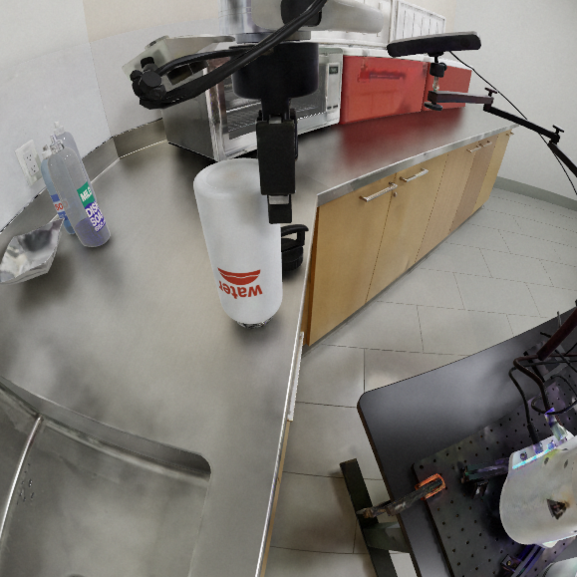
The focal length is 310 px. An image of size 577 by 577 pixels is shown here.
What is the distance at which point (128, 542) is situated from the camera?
39.2cm

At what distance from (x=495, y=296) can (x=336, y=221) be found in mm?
1381

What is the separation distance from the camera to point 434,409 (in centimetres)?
46.5

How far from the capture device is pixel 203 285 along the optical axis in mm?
509

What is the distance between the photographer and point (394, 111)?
1.249 m

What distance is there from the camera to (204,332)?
1.457 ft

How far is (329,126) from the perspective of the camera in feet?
3.536

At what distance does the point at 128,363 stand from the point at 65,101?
2.691 feet

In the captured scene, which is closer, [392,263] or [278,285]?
[278,285]

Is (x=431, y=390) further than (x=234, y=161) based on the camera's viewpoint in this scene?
Yes

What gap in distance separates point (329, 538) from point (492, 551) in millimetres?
778

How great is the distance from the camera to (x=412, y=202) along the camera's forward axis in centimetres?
116.3

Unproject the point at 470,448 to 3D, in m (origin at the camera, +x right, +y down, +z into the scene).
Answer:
(0.301, 0.264, 0.395)

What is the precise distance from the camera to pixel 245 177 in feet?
0.969

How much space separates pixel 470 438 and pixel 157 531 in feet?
1.946

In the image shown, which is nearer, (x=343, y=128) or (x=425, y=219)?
(x=343, y=128)

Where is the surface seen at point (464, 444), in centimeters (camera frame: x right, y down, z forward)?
(29.1, 25.7, 40.1)

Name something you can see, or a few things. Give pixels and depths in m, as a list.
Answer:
- crumpled silver container [37,244]: 0.578 m
- cabinet door [458,175]: 1.381 m
- white bottle [246,261]: 0.332 m
- clear soap bottle [74,187]: 0.475 m
